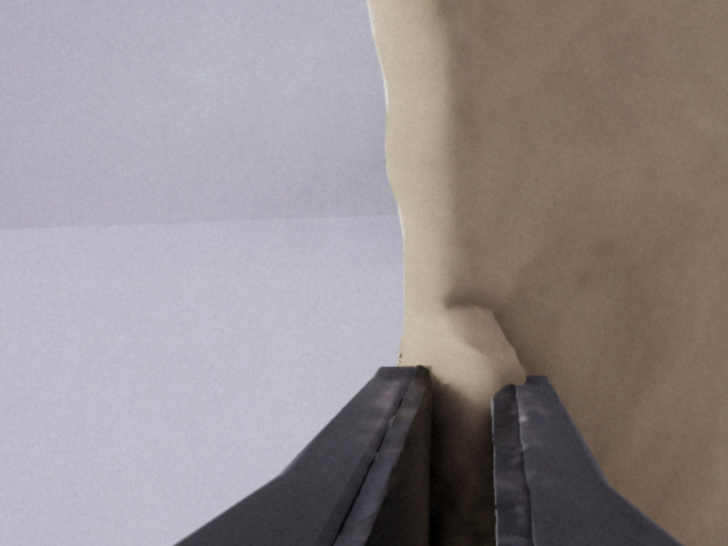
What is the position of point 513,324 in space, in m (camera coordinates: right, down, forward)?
(0.017, 0.006, 0.148)

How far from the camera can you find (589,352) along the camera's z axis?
15.7 centimetres

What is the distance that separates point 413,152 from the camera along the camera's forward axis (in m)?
0.152

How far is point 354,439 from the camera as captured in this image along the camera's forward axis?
114 mm

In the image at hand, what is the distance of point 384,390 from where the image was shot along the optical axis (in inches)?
5.13

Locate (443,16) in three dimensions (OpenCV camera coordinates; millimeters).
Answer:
(9, -30, 155)

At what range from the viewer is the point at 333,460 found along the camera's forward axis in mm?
108

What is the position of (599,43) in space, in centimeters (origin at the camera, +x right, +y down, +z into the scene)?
(2.9, -2.9, 16.3)

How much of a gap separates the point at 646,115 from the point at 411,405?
5.8cm

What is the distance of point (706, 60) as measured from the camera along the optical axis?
16.7 centimetres

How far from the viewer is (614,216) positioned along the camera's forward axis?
159mm

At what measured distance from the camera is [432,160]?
151mm

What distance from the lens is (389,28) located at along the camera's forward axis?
15.9 cm

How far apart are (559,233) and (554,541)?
0.069 meters

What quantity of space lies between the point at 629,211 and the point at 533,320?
0.021 meters
